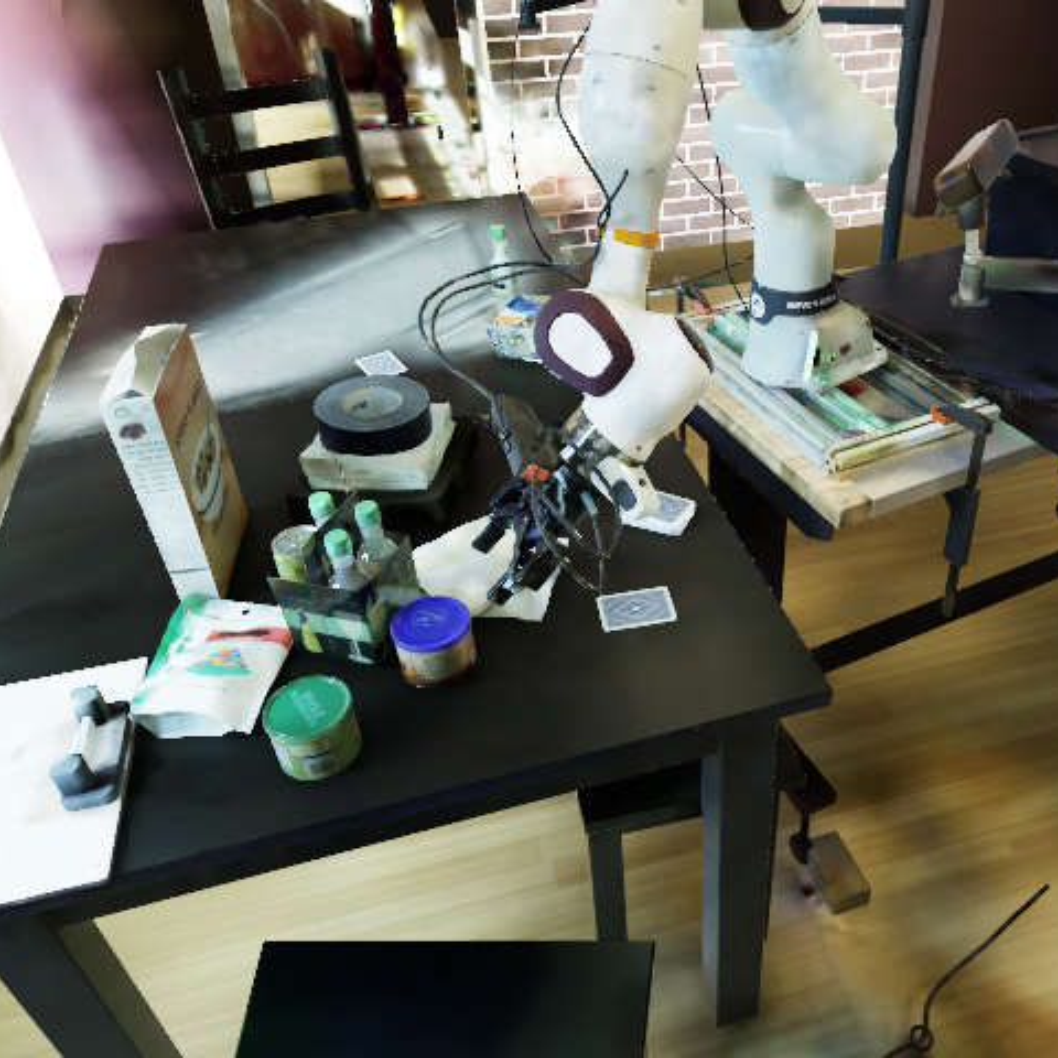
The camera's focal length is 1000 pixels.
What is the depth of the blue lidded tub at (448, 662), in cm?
107.9
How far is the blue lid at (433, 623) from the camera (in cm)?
106.2
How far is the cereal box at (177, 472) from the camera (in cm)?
115.8
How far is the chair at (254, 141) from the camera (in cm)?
232.9
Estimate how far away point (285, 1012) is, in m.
1.103
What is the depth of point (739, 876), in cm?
131.5
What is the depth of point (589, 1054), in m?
1.062
